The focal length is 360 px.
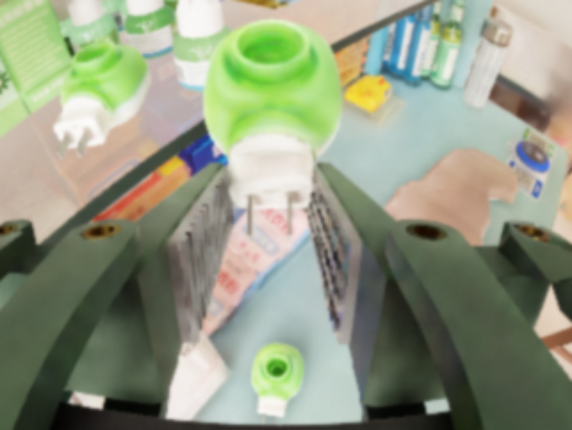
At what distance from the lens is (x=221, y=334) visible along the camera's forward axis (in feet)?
1.286

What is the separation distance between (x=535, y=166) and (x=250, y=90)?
66.7 cm

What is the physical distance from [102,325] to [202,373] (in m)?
0.280

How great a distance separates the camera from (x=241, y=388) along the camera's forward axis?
0.356 m

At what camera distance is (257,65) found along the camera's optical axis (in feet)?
0.350

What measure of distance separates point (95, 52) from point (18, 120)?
0.085 m

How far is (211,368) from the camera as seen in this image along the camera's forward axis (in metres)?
0.301

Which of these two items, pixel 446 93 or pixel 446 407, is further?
pixel 446 93

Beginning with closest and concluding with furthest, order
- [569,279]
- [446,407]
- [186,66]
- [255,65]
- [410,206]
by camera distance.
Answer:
[569,279] → [255,65] → [186,66] → [446,407] → [410,206]

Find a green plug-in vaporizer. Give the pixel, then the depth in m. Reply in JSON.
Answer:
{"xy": [280, 124], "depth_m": 0.109}

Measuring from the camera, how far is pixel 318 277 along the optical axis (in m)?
0.438

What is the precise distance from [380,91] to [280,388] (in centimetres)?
53.8

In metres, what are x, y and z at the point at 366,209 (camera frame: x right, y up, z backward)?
(0.016, 0.001, -0.071)

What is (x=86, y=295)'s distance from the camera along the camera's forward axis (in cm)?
3.0

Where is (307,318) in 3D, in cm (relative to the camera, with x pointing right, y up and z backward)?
(2.6, -12.2, -40.6)

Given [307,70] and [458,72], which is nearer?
[307,70]

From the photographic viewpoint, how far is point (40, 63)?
0.635 feet

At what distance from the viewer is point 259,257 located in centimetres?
44.1
